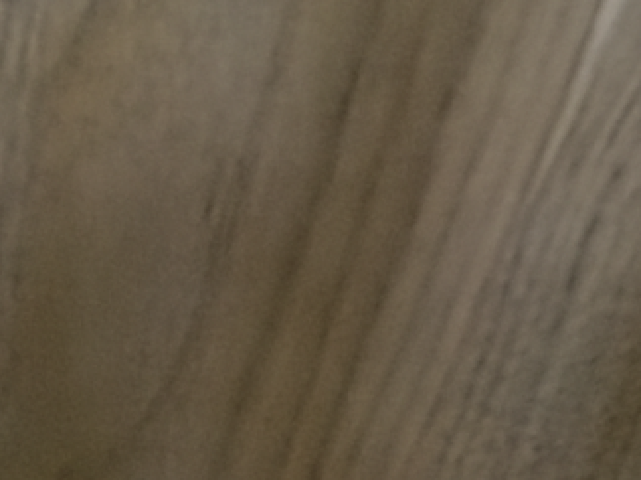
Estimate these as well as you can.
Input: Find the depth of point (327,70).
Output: 19.0 cm
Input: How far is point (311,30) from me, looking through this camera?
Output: 18.6 cm
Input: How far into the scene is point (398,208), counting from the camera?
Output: 20.4 cm
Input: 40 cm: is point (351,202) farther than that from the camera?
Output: no
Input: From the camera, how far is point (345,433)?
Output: 23.4 cm
